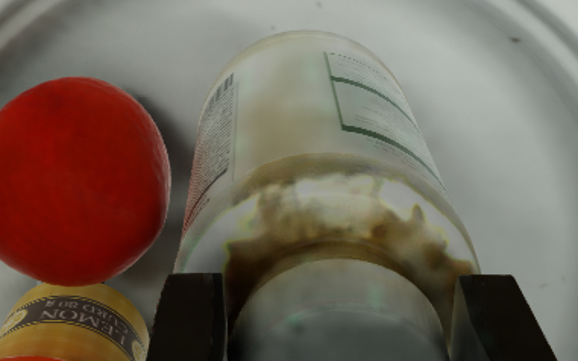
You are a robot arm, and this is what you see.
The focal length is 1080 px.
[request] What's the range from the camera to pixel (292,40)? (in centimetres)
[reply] 20
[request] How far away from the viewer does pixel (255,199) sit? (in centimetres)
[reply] 14
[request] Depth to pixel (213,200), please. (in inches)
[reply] 6
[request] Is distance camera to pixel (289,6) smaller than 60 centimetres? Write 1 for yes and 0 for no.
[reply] 1
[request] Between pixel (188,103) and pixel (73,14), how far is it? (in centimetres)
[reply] 3
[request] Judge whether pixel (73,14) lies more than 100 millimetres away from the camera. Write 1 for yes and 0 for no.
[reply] 1
